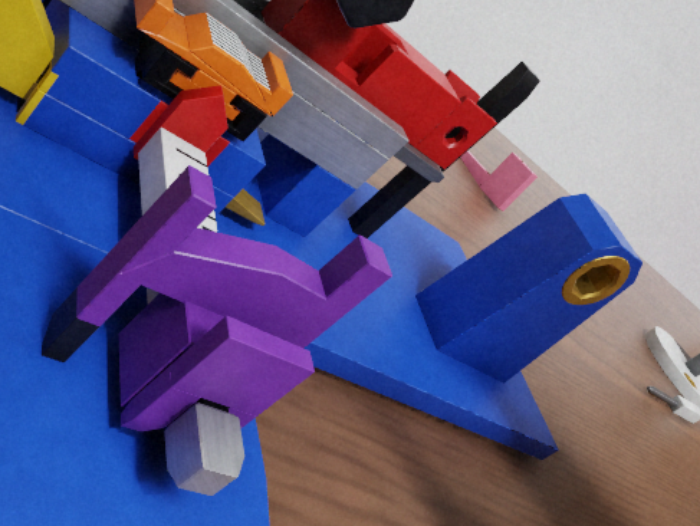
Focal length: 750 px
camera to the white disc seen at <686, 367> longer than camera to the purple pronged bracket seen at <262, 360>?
yes
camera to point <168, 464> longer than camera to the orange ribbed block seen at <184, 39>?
no
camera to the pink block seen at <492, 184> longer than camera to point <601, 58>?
no
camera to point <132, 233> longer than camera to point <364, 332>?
no
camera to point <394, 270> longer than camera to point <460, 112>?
yes
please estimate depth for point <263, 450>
around 18.6 cm
